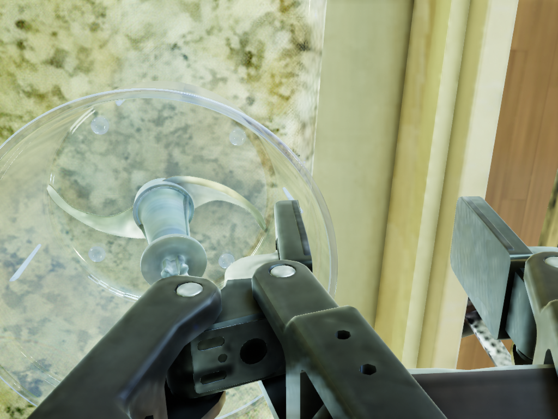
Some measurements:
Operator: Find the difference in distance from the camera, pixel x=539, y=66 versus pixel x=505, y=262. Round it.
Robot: 45 in.
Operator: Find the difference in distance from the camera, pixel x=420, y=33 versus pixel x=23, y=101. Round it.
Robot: 5 in.
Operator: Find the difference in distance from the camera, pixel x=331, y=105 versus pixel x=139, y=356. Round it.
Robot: 14 in.
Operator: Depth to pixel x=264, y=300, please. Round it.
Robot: Looks like 5 in.
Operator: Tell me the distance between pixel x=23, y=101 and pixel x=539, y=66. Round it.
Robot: About 47 in apart.
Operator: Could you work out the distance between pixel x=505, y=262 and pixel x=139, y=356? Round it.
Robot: Somewhere around 3 in.
